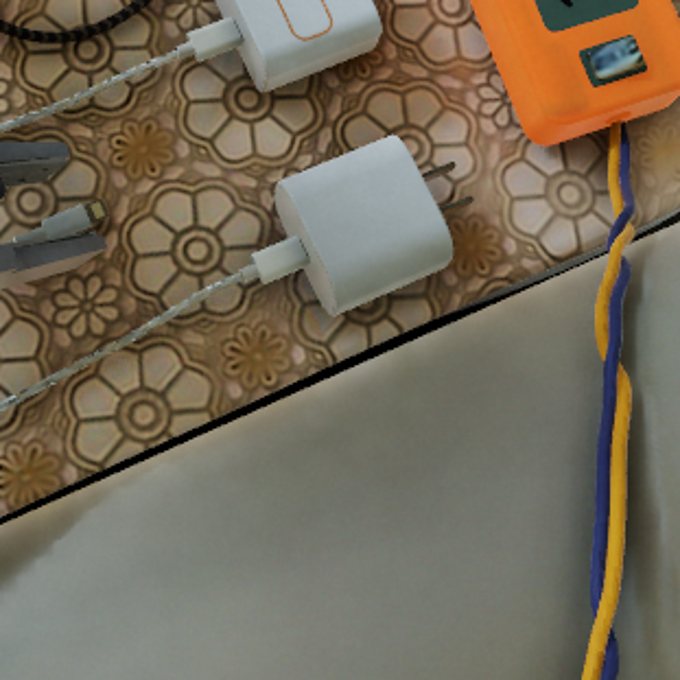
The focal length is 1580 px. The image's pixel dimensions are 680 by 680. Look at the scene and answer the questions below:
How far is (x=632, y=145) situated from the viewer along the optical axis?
0.534m

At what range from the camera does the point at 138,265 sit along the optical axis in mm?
503

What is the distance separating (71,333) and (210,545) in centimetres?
13.2

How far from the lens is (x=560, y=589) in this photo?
36.8 centimetres

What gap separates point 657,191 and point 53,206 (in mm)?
201

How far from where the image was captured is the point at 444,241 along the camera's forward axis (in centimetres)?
48.8

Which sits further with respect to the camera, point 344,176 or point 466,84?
point 466,84

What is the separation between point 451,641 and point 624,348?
0.095 m

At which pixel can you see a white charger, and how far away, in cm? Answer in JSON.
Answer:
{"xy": [350, 224], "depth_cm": 48.3}

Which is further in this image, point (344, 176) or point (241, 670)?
point (344, 176)

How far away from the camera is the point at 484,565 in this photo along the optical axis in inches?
14.63

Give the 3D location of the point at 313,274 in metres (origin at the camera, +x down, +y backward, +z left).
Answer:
(-0.021, -0.497, 0.008)

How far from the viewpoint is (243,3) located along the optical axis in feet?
1.627

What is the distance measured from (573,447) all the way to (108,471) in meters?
0.242

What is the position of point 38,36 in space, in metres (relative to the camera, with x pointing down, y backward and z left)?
(-0.099, -0.507, 0.098)

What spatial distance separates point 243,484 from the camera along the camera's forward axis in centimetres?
40.4

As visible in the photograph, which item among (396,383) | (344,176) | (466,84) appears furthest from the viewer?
(466,84)

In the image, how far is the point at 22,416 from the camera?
0.487 meters
